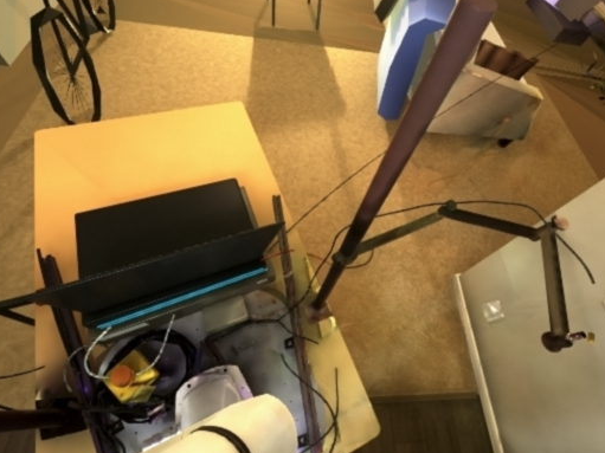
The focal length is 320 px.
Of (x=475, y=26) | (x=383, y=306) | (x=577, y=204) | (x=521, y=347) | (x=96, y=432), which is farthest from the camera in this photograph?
(x=383, y=306)

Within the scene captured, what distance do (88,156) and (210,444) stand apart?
3.435 feet

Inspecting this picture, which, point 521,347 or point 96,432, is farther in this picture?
point 521,347

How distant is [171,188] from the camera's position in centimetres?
104.6

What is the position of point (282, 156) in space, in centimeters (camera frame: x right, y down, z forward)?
(-13.2, -47.8, 211.6)

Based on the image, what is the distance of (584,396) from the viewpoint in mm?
1009

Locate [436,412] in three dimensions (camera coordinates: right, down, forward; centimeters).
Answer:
(63.0, 86.5, 149.8)

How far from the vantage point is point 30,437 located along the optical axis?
4.485ft

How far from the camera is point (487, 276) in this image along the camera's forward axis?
1.500 meters

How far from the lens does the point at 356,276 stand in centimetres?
177.3

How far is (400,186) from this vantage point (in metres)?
2.093

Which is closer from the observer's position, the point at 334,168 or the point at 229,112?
the point at 229,112

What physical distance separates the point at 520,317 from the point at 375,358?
0.681 m

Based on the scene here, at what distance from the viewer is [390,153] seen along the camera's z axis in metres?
0.329

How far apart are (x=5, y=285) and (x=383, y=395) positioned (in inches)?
72.25

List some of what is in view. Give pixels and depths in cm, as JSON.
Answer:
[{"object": "orange round knob", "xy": [118, 383], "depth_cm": 69.0}, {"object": "laptop", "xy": [120, 245], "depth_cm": 80.2}]

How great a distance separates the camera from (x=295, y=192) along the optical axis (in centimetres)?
199.4

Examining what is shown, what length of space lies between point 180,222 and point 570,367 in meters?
1.354
